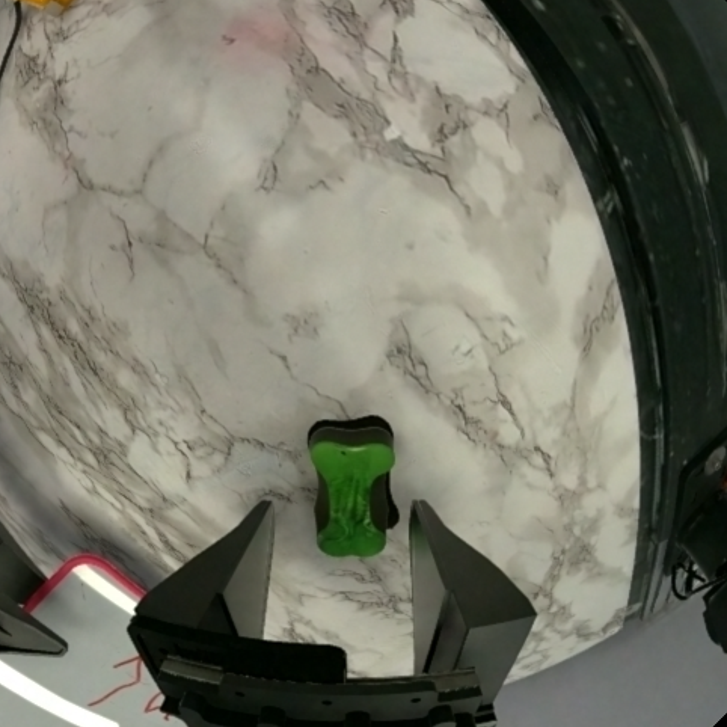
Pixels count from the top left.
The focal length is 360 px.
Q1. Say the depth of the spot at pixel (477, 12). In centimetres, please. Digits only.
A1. 9.5

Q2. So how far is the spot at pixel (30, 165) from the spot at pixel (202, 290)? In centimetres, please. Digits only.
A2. 13.0

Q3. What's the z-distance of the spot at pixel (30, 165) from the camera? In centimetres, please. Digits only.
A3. 10.5

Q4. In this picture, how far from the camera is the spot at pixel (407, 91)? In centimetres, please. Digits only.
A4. 11.1

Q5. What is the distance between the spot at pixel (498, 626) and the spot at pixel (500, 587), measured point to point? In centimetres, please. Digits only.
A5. 1.5

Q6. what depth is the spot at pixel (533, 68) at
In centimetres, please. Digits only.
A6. 11.4

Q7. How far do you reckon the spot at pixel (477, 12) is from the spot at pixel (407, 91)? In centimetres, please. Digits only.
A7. 5.7

